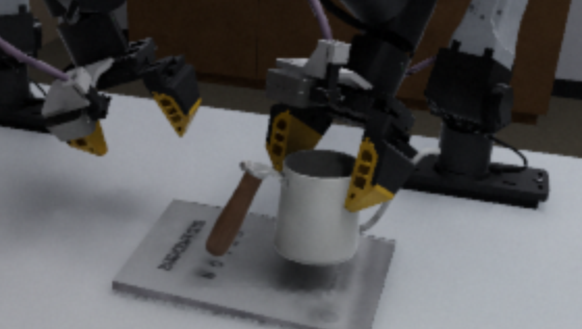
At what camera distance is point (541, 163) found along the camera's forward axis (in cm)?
101.7

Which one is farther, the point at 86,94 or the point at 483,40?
the point at 483,40

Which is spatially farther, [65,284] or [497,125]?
[497,125]

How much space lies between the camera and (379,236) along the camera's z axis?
2.711 ft

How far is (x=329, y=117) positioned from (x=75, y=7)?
25.2cm

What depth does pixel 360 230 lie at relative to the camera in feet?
2.370

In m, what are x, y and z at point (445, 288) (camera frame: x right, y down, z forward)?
(0.148, 0.119, 0.743)

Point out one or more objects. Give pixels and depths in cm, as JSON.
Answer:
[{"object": "gooseneck pot", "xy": [306, 190], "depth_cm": 66.2}]

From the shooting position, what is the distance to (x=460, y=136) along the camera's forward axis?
0.889 m

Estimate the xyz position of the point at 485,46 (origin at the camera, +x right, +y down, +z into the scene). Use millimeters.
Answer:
(207, -125, 845)

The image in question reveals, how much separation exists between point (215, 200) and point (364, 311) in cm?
26.1

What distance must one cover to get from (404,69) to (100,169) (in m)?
0.427

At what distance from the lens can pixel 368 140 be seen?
646mm

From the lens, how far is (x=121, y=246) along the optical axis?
0.781 m

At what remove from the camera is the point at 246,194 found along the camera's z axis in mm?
664

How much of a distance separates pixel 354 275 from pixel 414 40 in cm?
22.6

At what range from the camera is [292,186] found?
67.0 cm

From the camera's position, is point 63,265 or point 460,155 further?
point 460,155
